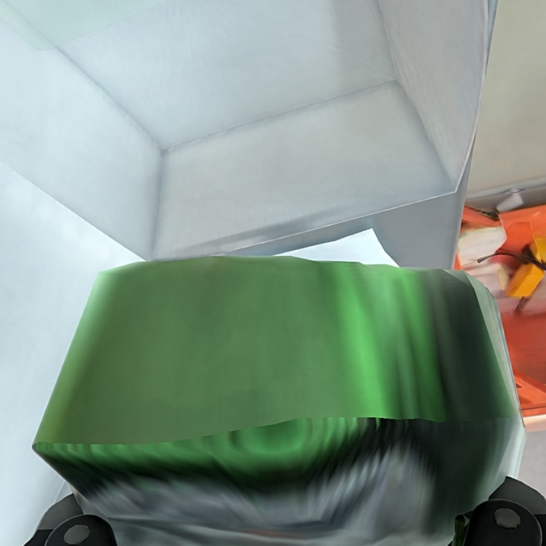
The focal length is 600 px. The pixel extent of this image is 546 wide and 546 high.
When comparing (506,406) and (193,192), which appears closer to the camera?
(506,406)

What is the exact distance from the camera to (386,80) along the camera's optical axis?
0.215 metres

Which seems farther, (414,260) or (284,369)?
(414,260)

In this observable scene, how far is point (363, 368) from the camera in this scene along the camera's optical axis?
101 mm

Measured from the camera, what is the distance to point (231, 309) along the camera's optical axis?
0.321ft

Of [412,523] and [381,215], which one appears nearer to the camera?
[412,523]

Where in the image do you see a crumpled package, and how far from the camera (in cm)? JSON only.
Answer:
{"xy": [242, 383], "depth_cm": 9.2}

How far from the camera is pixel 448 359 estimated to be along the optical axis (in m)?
0.111

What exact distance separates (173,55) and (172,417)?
0.137 meters

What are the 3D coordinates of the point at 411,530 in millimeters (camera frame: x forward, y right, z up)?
(106, 25, -46)

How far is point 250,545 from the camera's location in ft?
0.352

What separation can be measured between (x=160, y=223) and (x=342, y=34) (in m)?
0.103

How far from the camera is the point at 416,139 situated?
0.706 feet

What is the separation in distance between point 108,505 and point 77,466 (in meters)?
0.011

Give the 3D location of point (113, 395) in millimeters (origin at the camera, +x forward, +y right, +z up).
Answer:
(95, -25, -20)

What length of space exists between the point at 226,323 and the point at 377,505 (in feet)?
0.135

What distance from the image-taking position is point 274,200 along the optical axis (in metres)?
0.232

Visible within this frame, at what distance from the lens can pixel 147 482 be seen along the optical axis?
0.096 metres
